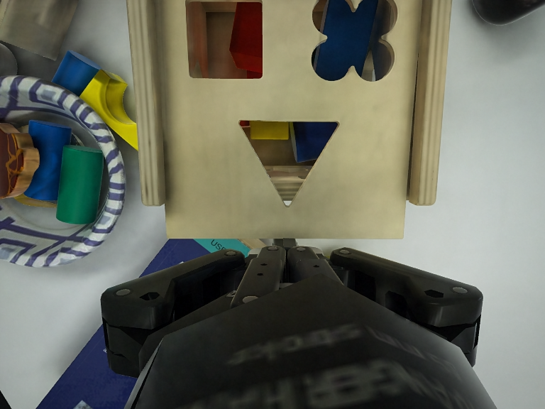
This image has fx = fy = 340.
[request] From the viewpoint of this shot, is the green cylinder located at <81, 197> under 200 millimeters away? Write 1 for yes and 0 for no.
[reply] 0
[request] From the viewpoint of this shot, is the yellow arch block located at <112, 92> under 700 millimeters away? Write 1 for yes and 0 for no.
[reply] 1
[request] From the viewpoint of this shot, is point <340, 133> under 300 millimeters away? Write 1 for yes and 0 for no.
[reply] 1
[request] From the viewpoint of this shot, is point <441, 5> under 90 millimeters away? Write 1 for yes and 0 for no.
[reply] 0
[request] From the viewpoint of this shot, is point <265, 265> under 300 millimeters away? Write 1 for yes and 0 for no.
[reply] 1
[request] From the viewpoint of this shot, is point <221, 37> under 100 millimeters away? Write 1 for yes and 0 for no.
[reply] 0
